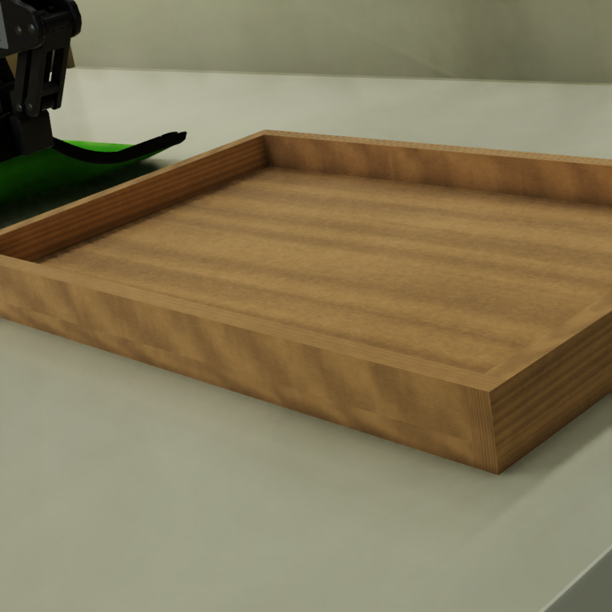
How far away does the wooden tray wall @ (269, 348) sit from the point where this was shot? Answer: about 0.381 metres
Camera distance of the point at (39, 274)? Answer: about 0.471 metres
Does the point at (581, 503) or the point at (364, 415) sit farther from the camera? Answer: the point at (364, 415)
Give me the depth of the point at (11, 567). Answer: about 0.323 metres
Quick check: how far is the point at (39, 274) from the wooden tray wall @ (269, 348)? Answer: about 0.131 metres
is the point at (67, 611) more distant from the lens than the point at (203, 454) Answer: no
What's the camera depth reading for the point at (131, 64)? Answer: about 1.039 metres
